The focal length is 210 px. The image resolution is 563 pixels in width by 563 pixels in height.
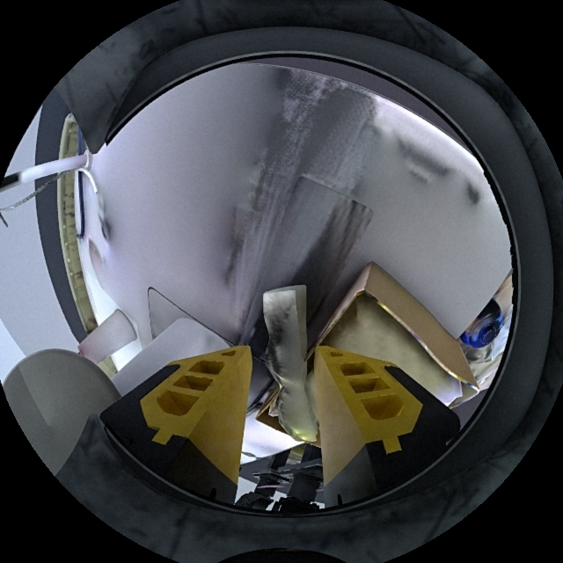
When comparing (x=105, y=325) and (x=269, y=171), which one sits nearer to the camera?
(x=269, y=171)

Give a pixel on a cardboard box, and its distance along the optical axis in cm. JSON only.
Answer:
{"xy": [373, 287], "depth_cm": 9.5}

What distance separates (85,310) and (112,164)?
781 millimetres

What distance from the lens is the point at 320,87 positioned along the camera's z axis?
82 mm

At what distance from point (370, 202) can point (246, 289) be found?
0.359 ft

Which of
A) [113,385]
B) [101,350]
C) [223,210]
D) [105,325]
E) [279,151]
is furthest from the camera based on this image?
[105,325]

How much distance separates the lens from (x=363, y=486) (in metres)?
0.025

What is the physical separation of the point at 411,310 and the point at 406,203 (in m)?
0.062

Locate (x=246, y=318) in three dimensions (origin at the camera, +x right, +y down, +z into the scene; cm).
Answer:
(-3.0, 3.2, 17.4)

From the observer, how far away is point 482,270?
0.091 m

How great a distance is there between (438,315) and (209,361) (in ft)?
0.479

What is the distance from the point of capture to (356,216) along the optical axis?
11.0cm

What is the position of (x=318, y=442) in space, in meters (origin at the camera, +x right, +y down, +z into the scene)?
(0.042, 0.180, 0.180)

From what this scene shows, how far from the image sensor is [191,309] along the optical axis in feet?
0.644

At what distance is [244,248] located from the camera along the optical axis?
0.477 feet

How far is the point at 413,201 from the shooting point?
3.74 inches

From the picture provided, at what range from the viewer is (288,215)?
0.123 meters
